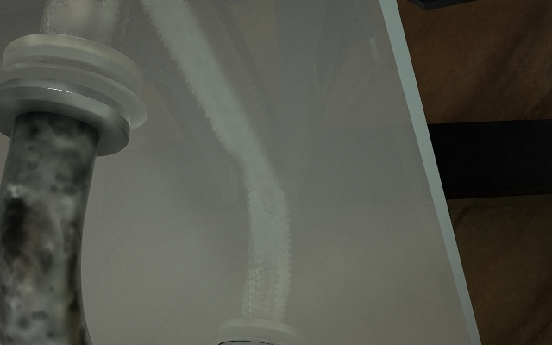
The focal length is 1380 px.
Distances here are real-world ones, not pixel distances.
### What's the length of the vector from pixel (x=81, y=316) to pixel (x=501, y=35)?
Around 1.35 m

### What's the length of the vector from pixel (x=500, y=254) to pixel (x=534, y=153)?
Around 0.13 m

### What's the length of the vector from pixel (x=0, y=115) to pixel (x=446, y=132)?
Around 1.17 m

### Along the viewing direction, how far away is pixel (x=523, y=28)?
Around 1.60 m

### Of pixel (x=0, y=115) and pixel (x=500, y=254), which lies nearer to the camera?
Pixel (x=0, y=115)

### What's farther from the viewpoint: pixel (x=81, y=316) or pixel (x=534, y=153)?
Pixel (x=534, y=153)

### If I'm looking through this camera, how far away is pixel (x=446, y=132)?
Around 1.44 m

